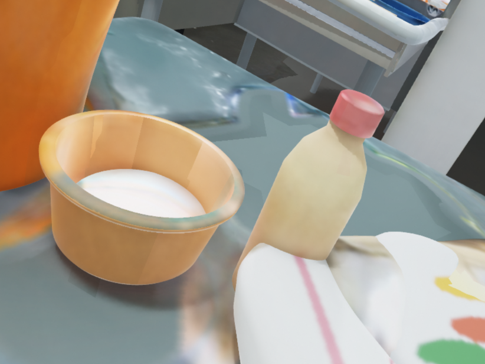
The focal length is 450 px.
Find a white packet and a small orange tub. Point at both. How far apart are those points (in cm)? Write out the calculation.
White packet: pixel (302, 358), depth ≈ 22.1 cm
Small orange tub: pixel (156, 190), depth ≈ 33.0 cm
Difference across the image ≈ 13.2 cm
Depth difference = 33.0 - 22.1 = 10.9 cm
Total distance = √(difference across the image² + depth difference²) = √(13.2² + 10.9²) = 17.1 cm
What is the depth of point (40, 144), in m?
0.259
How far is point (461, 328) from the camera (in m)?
0.280
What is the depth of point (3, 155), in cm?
28.9
